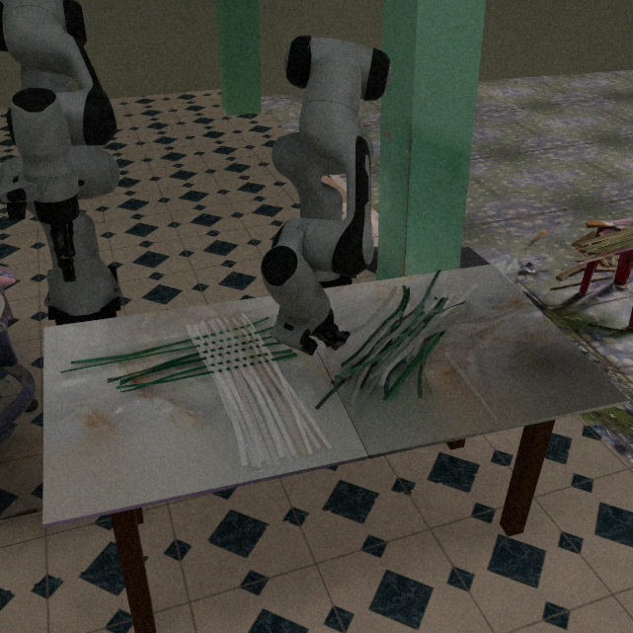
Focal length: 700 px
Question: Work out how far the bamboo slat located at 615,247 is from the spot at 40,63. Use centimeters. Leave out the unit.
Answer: 217

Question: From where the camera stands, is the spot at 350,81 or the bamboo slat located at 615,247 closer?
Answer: spot at 350,81

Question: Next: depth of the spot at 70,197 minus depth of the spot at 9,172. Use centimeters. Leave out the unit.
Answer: -27

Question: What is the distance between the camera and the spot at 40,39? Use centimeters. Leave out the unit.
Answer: 132

